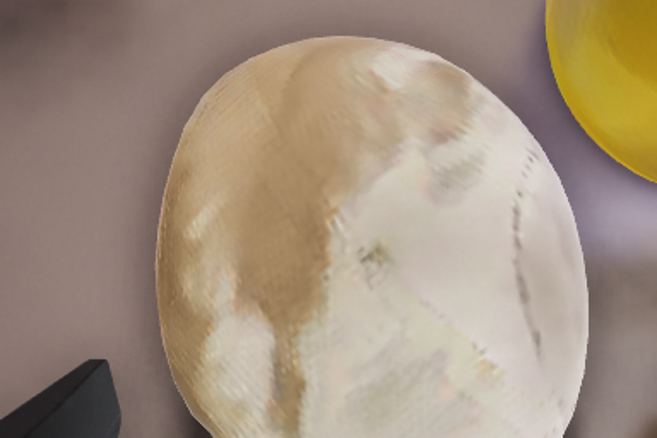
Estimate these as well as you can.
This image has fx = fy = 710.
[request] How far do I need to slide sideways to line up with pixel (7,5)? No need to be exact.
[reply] 9 cm to the left
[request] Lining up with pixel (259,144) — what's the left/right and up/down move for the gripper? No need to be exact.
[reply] 2 cm to the left and 3 cm up
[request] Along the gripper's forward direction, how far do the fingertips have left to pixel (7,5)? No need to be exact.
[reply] 8 cm
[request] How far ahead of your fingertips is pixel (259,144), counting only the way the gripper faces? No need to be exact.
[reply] 3 cm
